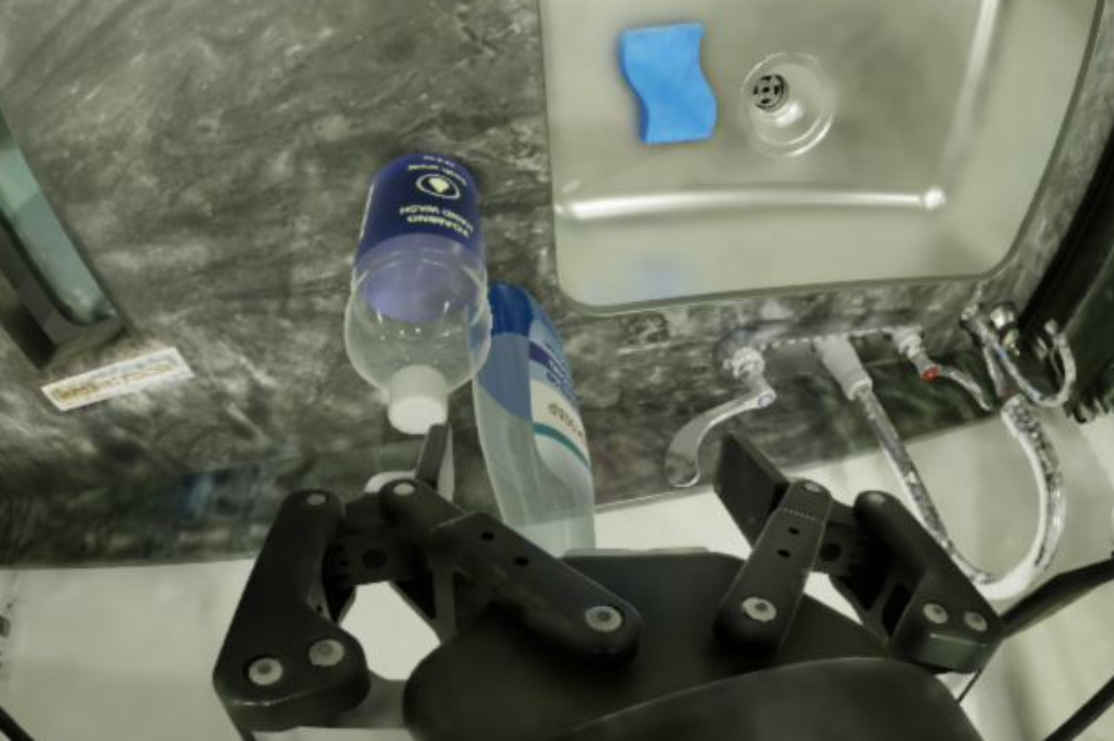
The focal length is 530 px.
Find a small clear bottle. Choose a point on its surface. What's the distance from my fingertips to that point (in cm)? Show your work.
Where the fingertips would meet: at (585, 438), depth ≈ 17.4 cm
Small clear bottle: at (417, 260), depth ≈ 20.3 cm
Forward = object depth − fingertip depth = 20.3 − 17.4 = 2.9 cm
Right of the fingertips ≈ -6.3 cm
Down from the fingertips ≈ -7.0 cm
Straight-line distance = √(forward² + right² + down²) = √(2.9² + (-6.3)² + (-7.0)²) = 9.9 cm
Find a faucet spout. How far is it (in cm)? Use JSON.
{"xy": [1000, 583], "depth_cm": 23.9}
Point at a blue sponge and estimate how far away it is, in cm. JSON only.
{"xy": [662, 100], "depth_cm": 38.4}
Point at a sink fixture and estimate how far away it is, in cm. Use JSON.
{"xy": [978, 333], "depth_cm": 43.5}
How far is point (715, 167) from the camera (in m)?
0.459
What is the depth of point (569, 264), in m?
0.440
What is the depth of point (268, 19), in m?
0.199
